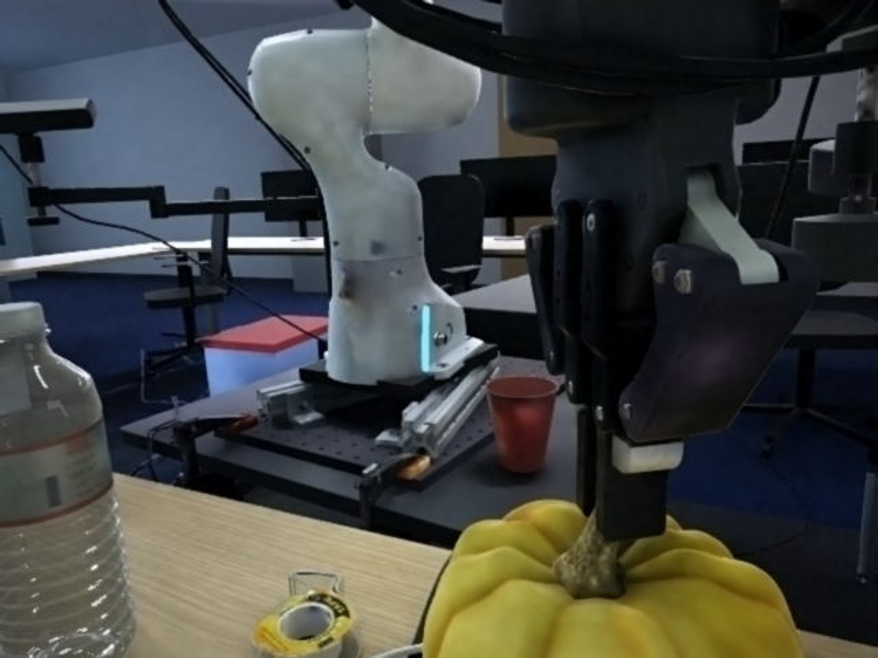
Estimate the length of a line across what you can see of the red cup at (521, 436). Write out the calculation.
Real span ~ 10.3 cm
Edge pixels: (521, 375), (521, 472)
Apparent span = 472 - 375 = 97 px
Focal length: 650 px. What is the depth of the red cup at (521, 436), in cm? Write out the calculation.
Distance = focal length * real span / apparent span = 650 * 10.3 / 97 = 69.0 cm
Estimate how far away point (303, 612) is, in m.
0.354
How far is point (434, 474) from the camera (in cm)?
63.7
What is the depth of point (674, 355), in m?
0.149
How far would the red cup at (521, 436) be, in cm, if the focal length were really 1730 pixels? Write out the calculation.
Distance = focal length * real span / apparent span = 1730 * 10.3 / 97 = 183.7 cm
